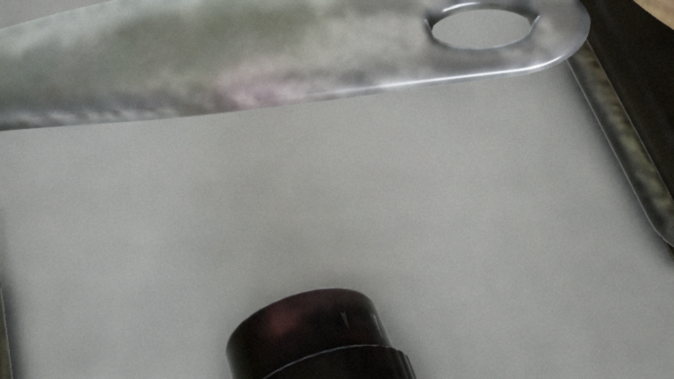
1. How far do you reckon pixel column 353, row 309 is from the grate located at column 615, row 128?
101 millimeters
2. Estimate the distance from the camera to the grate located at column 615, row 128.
316 millimeters
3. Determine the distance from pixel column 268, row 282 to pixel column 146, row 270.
34 millimeters
